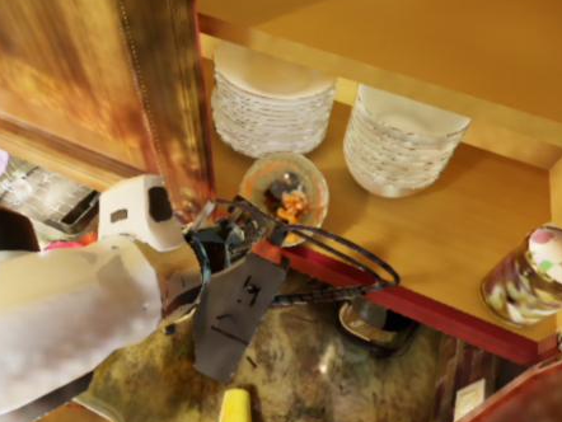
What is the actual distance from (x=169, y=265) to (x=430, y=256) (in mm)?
372

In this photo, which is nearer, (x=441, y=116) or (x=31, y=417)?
(x=31, y=417)

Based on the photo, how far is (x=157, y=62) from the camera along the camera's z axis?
318 millimetres

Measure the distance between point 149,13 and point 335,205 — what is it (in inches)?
14.01

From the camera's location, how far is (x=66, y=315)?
0.709 ft

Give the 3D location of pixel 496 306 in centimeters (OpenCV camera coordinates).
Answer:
(27.1, 12.1, 44.7)

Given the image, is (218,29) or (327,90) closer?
(218,29)

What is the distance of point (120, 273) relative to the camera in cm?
25.7

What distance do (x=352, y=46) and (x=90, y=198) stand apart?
3.024 ft

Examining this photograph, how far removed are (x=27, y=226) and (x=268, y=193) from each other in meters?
0.284

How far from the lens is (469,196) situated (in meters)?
0.584

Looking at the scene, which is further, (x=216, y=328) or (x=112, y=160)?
(x=112, y=160)

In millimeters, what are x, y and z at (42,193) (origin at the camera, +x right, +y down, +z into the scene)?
(-741, -53, 1158)

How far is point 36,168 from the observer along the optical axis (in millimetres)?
1214

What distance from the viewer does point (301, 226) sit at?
24.4 cm

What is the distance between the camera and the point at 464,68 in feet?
1.037

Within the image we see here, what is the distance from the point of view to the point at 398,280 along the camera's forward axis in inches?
9.76
